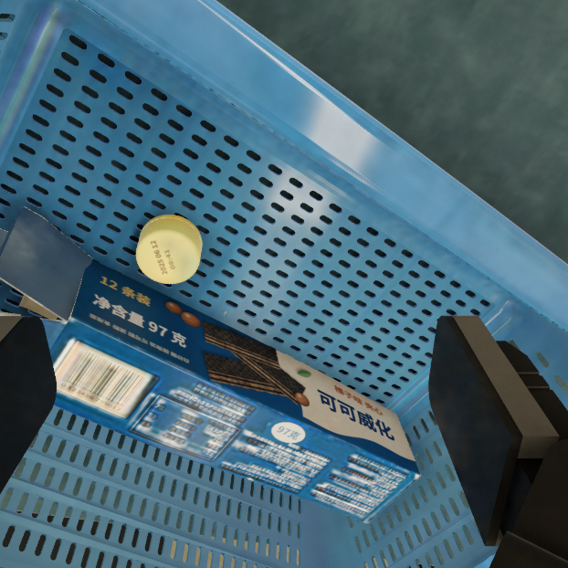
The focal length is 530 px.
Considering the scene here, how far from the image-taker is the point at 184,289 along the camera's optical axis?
0.282 metres

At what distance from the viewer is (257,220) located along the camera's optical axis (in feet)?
0.864

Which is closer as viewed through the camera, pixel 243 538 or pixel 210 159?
pixel 210 159

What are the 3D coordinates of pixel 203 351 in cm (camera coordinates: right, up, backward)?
(-4.0, -3.3, -26.6)

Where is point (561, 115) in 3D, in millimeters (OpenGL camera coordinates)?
(130, 79, -250)

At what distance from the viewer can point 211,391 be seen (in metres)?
0.254

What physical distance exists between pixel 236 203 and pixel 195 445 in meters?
0.124

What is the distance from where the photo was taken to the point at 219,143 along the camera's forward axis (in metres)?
0.241

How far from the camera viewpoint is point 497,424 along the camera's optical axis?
78mm

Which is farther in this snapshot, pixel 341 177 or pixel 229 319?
pixel 229 319

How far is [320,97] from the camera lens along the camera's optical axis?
134 millimetres

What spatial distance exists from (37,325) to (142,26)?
71mm

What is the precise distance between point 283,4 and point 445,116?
88 millimetres

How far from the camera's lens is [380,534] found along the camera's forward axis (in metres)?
0.329

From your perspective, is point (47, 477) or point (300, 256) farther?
point (47, 477)

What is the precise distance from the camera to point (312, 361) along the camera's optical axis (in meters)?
0.316

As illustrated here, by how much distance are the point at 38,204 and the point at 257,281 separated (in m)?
0.113
